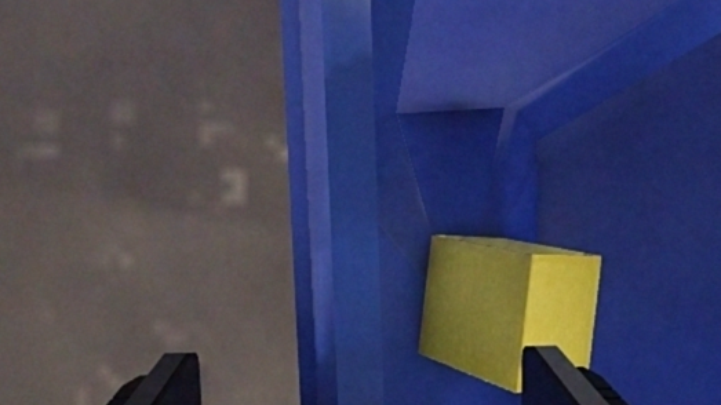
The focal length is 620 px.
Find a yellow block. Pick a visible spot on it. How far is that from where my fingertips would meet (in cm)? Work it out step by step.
Where the fingertips would meet: pixel (360, 385), depth ≈ 14.4 cm
Yellow block: pixel (479, 307), depth ≈ 27.9 cm
Ahead = object depth - fingertip depth = 27.9 - 14.4 = 13.5 cm
Right of the fingertips ≈ 5.7 cm
Down from the fingertips ≈ 1.1 cm
Straight-line distance = √(ahead² + right² + down²) = √(13.5² + 5.7² + 1.1²) = 14.7 cm
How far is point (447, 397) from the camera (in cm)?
32.1
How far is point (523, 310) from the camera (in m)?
0.261
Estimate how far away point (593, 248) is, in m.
0.355
